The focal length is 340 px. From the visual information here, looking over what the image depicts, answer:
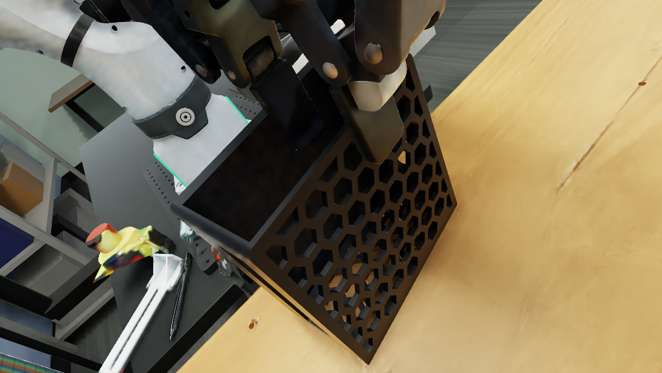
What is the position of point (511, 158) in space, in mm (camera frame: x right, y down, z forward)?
(146, -22, 274)

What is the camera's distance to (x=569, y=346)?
0.179 meters

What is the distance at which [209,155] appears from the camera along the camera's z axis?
1.723 ft

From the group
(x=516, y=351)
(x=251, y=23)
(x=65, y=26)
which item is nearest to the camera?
(x=251, y=23)

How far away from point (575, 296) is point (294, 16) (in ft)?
0.687

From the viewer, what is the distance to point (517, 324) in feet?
0.645

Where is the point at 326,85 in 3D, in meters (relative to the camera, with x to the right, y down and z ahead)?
(-0.003, -0.069, 0.235)

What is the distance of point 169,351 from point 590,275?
1.460 ft

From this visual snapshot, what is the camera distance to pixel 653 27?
0.301m

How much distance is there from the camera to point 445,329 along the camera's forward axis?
0.211 m

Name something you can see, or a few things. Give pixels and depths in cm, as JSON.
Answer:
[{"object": "white bracket", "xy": [137, 324], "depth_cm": 47.3}, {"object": "black pen", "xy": [176, 307], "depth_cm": 45.3}]

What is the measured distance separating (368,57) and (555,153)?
23.7 cm

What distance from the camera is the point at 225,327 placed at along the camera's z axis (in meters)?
0.288

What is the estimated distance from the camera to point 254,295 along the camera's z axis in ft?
0.974

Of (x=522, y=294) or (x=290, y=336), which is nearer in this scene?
(x=522, y=294)

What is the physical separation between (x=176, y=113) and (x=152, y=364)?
1.066ft

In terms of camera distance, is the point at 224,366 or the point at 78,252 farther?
the point at 78,252

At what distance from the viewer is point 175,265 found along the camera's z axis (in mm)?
515
